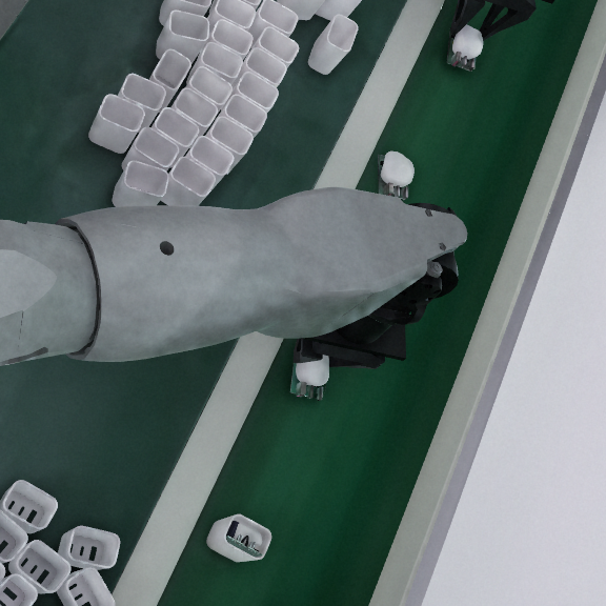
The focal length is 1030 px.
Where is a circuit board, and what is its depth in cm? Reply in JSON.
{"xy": [309, 386], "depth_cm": 102.4}
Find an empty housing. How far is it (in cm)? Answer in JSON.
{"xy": [106, 128], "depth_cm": 100.5}
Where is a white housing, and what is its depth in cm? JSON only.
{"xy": [241, 546], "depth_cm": 92.7}
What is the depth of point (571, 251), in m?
0.629
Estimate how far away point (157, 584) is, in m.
0.936
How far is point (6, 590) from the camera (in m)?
0.892
